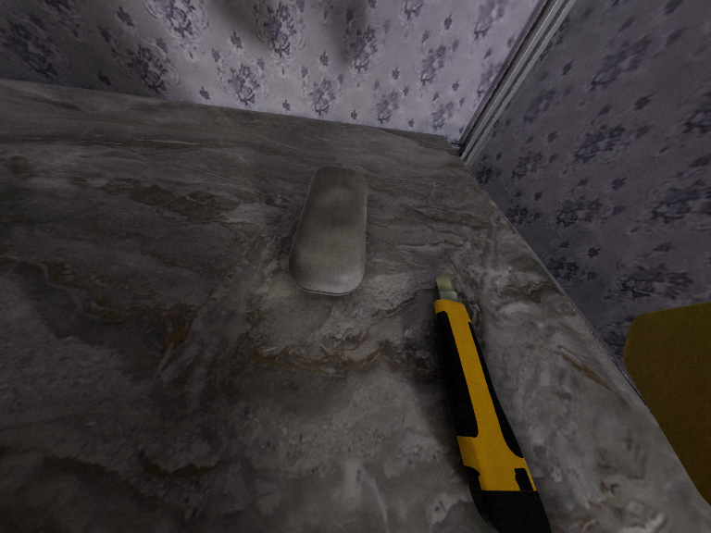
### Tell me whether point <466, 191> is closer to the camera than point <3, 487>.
no

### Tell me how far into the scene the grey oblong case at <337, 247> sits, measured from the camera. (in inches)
It's about 6.6 inches away.

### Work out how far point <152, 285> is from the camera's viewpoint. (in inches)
The camera is 6.3 inches from point <152, 285>.

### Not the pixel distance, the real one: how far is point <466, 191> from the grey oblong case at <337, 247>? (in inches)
They're about 10.5 inches apart.

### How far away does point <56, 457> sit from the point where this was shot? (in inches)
4.1 inches, roughly.

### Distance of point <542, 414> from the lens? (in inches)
Its depth is about 6.4 inches.

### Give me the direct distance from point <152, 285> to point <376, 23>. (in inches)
Roughly 16.3 inches in a straight line.

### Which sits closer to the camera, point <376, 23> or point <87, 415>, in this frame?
Point <87, 415> is closest.

